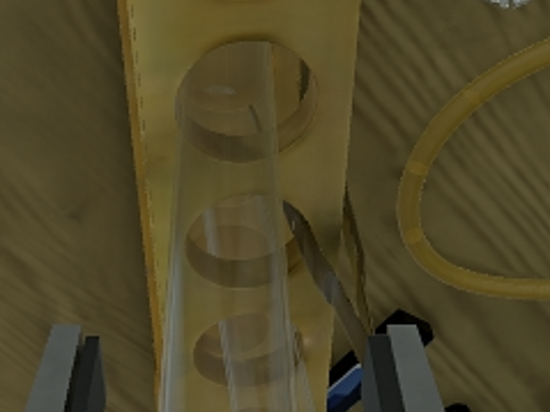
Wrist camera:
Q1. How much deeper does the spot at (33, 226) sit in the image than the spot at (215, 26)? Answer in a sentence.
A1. That's about 0.196 m.

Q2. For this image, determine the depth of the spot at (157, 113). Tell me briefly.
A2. Roughly 0.169 m.

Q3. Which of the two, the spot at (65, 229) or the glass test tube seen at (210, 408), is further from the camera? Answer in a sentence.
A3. The spot at (65, 229) is further.

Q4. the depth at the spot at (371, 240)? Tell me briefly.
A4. Somewhere near 0.376 m.

